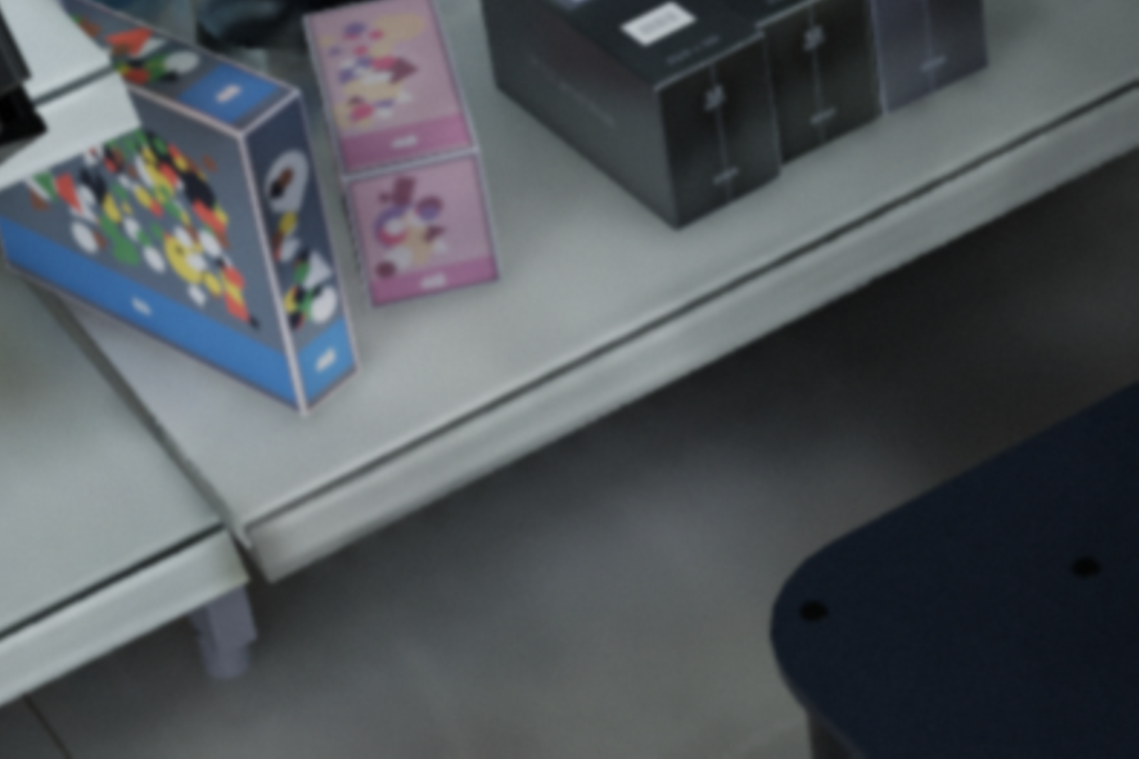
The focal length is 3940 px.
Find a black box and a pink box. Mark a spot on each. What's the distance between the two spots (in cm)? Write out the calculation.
Black box: at (808, 90), depth ~ 219.4 cm
Pink box: at (436, 206), depth ~ 214.0 cm
Offset in the image plane ~ 21.9 cm
Depth offset = 219.4 - 214.0 = 5.4 cm
Distance = sqrt(offset in the image plane**2 + depth offset**2) = sqrt(21.9**2 + 5.4**2) = 22.6 cm
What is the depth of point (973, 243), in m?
2.391
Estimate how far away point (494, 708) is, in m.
2.146
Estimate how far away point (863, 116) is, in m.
2.223
